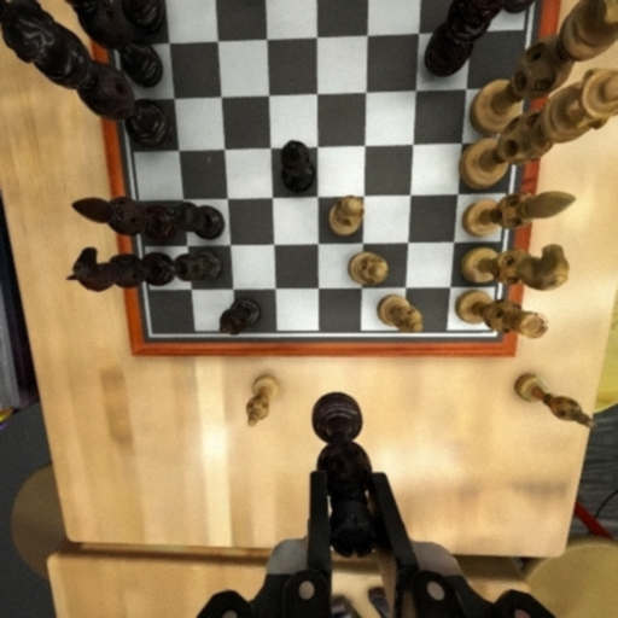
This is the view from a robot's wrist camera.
Looking at this photo, what's the depth of the spot at pixel (481, 291)? Roughly is fine.
Answer:
Approx. 24 cm.
Looking at this photo, what's the depth of the spot at pixel (558, 115)? Roughly is fine.
Answer:
Approx. 15 cm.
Looking at this photo, what's the depth of the spot at pixel (538, 191)? Roughly is fine.
Answer:
Approx. 25 cm.
